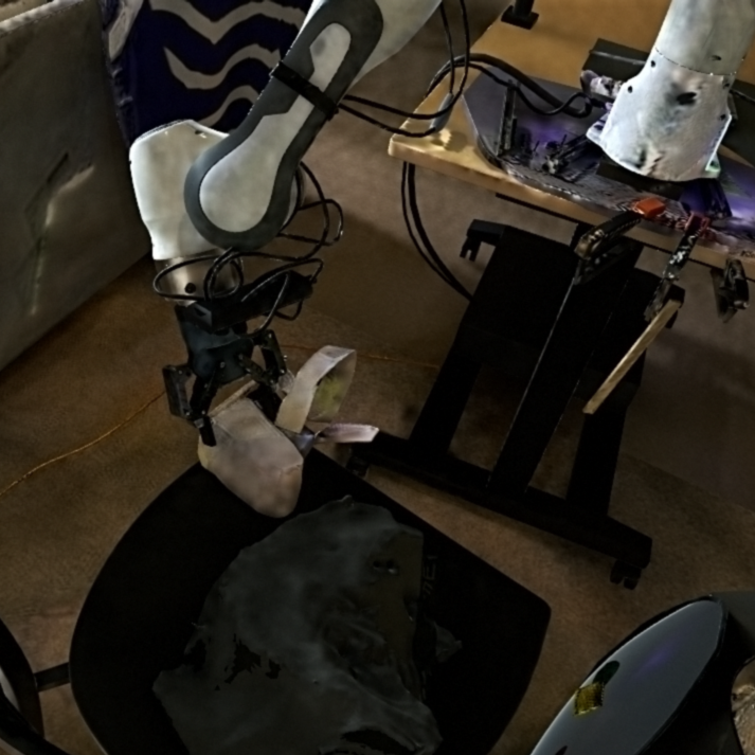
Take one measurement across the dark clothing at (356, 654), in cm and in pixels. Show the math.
Real span ≈ 27.6 cm
Edge pixels: (184, 654), (452, 654)
Span in the image = 452 − 184 = 268 px
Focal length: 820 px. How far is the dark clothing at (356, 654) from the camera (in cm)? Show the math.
Depth = focal length × real span / span in the image = 820 × 27.6 / 268 = 84.4 cm
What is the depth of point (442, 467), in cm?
158.1
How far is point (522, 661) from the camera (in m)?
0.906
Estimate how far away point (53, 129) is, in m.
1.295
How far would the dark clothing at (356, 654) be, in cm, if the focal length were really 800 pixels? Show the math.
Depth = focal length × real span / span in the image = 800 × 27.6 / 268 = 82.4 cm
